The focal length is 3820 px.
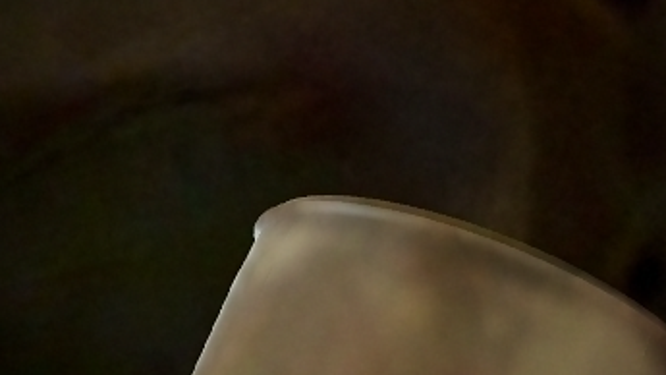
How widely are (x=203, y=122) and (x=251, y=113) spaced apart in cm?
2.5

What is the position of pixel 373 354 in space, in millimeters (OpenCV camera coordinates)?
(13, 55, 1249)

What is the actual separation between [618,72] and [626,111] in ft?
0.068

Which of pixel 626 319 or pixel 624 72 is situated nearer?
pixel 626 319

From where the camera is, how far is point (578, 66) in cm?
191.5

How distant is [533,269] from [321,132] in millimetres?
652

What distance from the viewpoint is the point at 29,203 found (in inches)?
74.56

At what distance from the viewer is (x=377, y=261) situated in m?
1.265

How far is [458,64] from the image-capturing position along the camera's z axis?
1.916 m

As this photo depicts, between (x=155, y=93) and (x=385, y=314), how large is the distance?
0.672 meters

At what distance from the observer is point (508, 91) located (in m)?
1.911

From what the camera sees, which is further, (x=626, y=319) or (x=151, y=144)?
(x=151, y=144)

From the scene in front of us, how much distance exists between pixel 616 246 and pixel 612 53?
10.2 centimetres

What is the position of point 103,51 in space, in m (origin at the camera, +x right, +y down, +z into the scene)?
(-0.115, -0.068, 1.920)

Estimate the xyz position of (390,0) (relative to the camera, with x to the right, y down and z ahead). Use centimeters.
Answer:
(2.9, -9.4, 192.7)

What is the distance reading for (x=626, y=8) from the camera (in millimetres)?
1925

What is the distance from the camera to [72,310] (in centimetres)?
187.6

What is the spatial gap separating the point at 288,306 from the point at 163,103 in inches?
25.38

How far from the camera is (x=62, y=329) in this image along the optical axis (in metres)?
1.873

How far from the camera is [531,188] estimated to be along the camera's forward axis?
189.4 centimetres

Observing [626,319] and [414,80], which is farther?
[414,80]
